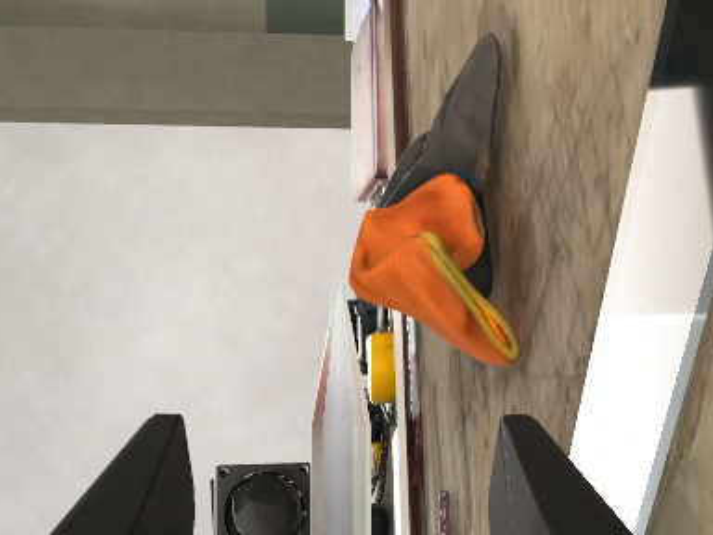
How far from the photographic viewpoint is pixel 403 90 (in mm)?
886

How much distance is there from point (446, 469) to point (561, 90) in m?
0.350

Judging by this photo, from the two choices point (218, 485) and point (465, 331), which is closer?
point (218, 485)

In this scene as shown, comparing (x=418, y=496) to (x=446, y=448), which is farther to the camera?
(x=418, y=496)

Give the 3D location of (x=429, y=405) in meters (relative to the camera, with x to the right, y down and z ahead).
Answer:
(0.060, 0.114, 0.750)

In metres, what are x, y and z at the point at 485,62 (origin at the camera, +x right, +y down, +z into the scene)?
(0.070, -0.112, 0.496)

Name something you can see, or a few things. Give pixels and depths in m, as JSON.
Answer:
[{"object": "long brown bar", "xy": [411, 430], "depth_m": 0.779}, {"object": "long dark flat strip", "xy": [654, 259], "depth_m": 0.301}]

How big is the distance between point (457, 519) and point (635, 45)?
1.308 ft

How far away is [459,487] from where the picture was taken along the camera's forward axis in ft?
2.064

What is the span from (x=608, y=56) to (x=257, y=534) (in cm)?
23.4

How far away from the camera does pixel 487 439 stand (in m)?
0.550

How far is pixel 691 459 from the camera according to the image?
283mm

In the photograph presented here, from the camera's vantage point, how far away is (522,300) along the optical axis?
18.70 inches

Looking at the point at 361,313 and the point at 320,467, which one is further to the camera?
the point at 361,313

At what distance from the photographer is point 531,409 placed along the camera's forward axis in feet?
1.497

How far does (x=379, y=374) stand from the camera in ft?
2.820

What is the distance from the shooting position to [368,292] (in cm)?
51.4

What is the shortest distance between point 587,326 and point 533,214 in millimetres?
94
